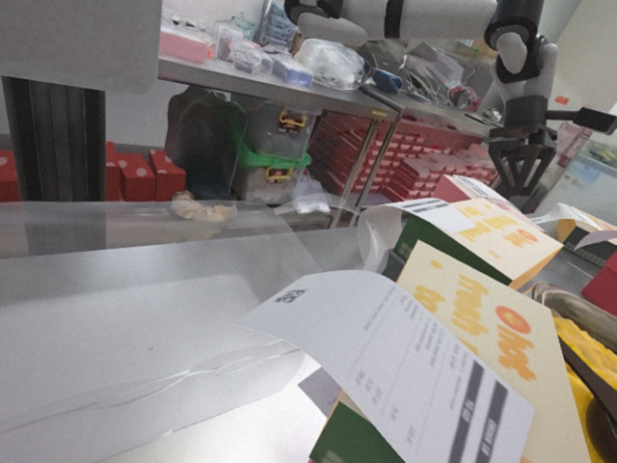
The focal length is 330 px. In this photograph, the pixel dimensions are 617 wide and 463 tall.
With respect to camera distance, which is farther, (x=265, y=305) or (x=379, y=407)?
(x=265, y=305)

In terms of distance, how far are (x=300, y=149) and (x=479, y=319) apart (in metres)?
1.417

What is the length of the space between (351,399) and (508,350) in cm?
11.4

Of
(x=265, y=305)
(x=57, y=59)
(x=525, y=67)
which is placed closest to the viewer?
(x=265, y=305)

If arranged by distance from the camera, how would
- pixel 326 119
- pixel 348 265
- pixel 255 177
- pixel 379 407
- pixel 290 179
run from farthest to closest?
pixel 326 119 → pixel 290 179 → pixel 255 177 → pixel 348 265 → pixel 379 407

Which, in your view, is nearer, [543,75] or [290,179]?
[543,75]

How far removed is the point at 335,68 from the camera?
157.6 centimetres

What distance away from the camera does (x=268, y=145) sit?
1448 mm

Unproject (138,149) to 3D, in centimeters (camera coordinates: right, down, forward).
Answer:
(-91.2, -44.2, 179.6)

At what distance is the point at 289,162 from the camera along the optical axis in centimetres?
159.7

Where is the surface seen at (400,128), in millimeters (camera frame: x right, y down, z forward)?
(577, -644, 2099)

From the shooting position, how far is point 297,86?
1371 millimetres

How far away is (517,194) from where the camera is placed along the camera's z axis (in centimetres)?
51.0

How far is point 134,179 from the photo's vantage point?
134.4cm

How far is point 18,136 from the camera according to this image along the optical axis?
1.323 ft

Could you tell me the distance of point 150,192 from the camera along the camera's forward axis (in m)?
1.416

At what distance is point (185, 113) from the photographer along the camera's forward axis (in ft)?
4.459

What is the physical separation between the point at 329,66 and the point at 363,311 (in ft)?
5.316

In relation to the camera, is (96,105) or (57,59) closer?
(57,59)

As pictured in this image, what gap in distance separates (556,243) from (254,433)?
1.278ft

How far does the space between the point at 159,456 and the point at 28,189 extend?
419 mm

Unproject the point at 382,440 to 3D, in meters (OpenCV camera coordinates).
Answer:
(0.029, 0.082, 0.131)

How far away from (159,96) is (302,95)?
93.9 centimetres
